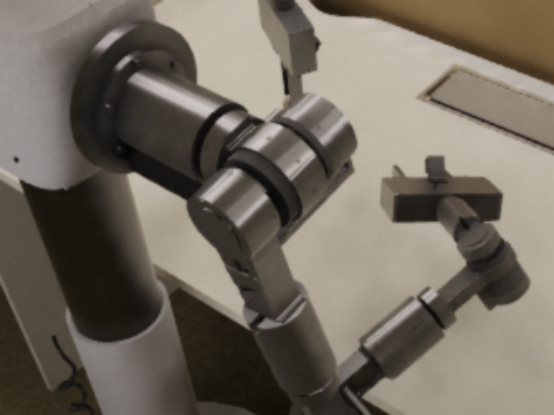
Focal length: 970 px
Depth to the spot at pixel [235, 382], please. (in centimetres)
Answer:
249.2
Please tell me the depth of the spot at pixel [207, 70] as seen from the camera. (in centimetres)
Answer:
204.2
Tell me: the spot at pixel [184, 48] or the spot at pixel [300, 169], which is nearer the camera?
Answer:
spot at pixel [300, 169]
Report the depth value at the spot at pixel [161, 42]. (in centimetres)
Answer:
109.5
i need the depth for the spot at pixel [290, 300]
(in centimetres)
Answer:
103.2
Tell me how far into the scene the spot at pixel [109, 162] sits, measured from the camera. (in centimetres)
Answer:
110.7
